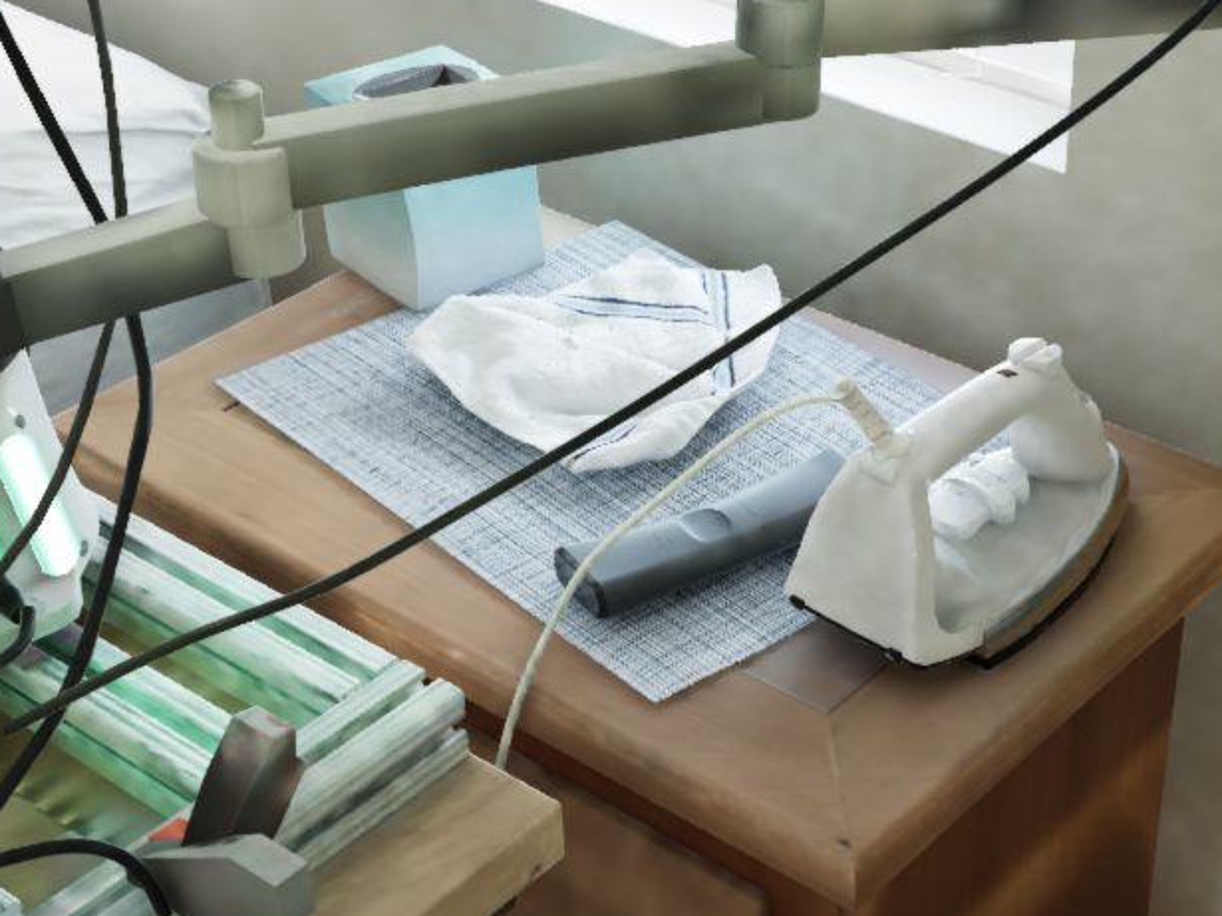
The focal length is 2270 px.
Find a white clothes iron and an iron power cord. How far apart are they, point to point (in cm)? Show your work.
White clothes iron: pixel (1000, 547), depth ≈ 121.5 cm
Iron power cord: pixel (803, 400), depth ≈ 112.4 cm
Difference in the image plane ≈ 12.9 cm
Depth difference = 121.5 - 112.4 = 9.1 cm
Straight-line distance = √(difference in the image plane² + depth difference²) = √(12.9² + 9.1²) = 15.8 cm
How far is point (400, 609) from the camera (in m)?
1.253
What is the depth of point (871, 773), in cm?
113.6
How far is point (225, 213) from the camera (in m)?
0.691
